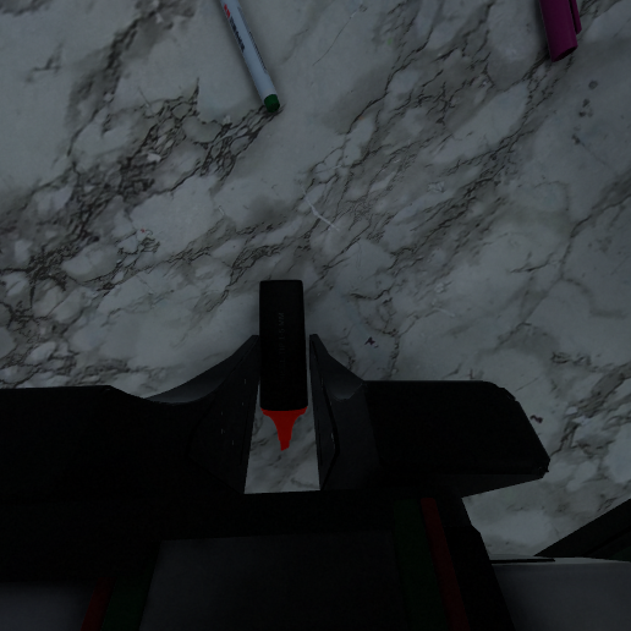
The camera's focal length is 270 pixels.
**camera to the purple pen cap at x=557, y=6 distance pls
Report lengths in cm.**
About 16.6cm.

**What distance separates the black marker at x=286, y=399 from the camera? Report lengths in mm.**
It's about 143mm away.

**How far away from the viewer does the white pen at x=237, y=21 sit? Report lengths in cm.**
15.5cm from the camera.

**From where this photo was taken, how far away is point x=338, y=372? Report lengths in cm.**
It's roughly 9.1cm from the lens.

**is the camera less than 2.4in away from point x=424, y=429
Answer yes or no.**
yes

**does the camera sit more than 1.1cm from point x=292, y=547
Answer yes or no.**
yes

